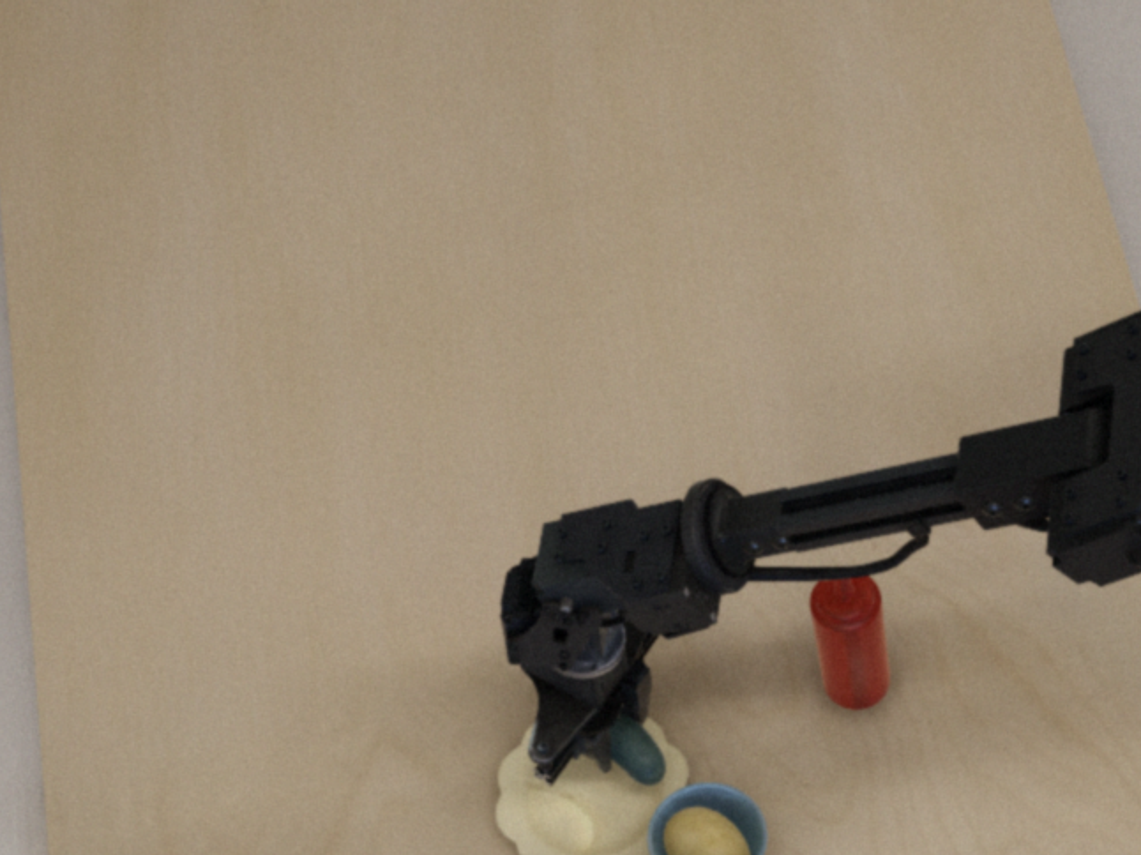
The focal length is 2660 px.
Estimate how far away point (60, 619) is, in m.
1.40
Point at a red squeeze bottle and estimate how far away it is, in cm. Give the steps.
Position in the image: (861, 615)
Edges: (817, 648), (886, 638)
Apparent span = sqrt((886 - 817)^2 + (648 - 638)^2) = 70 px
Real span ≈ 3.4 cm
Depth = focal length * real span / apparent span = 2660 * 3.4 / 70 = 129.2 cm
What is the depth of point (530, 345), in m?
1.47
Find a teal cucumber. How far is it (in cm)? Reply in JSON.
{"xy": [634, 756], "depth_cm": 130.0}
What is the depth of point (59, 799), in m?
1.35
